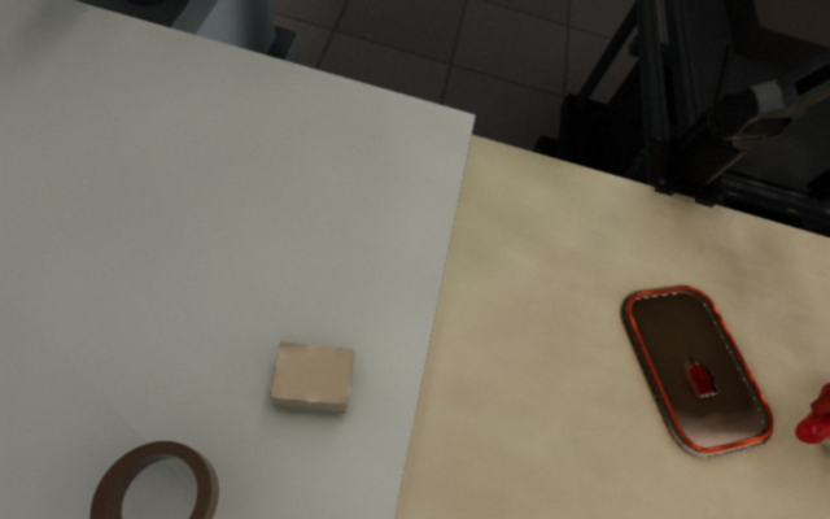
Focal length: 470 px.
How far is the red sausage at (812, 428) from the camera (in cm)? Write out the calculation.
Real size ~ 3.7 cm
Opposite edges: (812, 411), (812, 445)
Size in the image = 445 - 411 = 34 px
Depth = focal length * real size / size in the image = 470 * 3.7 / 34 = 51.1 cm
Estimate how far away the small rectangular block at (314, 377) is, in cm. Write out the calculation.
Real size ~ 8.1 cm
Opposite edges: (273, 373), (351, 382)
Size in the image = sqrt((351 - 273)**2 + (382 - 373)**2) = 79 px
Depth = focal length * real size / size in the image = 470 * 8.1 / 79 = 48.2 cm
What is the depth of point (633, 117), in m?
1.314
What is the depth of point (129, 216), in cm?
60.0
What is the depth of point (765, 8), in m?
1.036
